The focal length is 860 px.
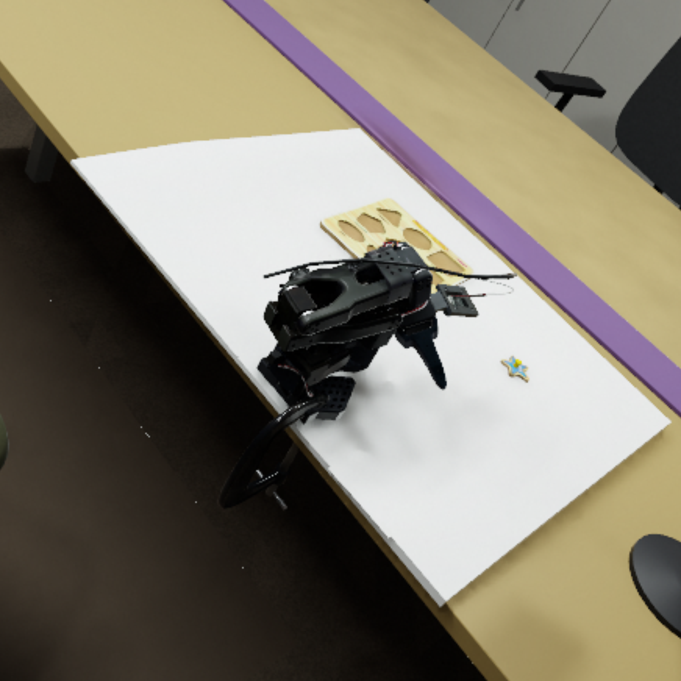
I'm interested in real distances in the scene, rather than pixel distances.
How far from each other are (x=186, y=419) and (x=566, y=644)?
1143mm

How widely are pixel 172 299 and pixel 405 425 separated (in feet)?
4.105

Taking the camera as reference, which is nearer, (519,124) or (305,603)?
(305,603)

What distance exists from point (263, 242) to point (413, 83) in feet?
2.703

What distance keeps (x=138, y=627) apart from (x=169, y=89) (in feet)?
2.974

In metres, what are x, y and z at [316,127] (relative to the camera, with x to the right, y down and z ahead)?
(-0.042, -0.367, 1.454)

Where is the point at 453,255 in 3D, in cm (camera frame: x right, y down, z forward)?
(17.1, -12.9, 128.9)

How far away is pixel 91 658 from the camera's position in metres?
1.439

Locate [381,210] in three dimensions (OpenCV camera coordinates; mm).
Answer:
(63, -200, 1299)

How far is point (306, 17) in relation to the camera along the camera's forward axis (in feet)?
5.879

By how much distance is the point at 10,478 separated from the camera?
62.86 inches

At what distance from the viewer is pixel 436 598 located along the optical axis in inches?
33.64

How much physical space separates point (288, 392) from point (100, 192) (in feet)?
1.244

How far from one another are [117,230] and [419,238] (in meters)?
1.167

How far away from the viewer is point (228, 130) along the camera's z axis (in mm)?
1321

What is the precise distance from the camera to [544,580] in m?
0.939

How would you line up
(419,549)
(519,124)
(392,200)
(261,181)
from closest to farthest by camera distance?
(419,549), (261,181), (392,200), (519,124)

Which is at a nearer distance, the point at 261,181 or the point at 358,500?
the point at 358,500

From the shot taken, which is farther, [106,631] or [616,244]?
[616,244]

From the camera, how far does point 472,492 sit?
0.959 m

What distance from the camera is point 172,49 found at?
1431 millimetres

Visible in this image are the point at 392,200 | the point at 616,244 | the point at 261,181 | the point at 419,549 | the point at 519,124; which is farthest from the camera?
the point at 519,124

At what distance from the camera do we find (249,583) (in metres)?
1.663
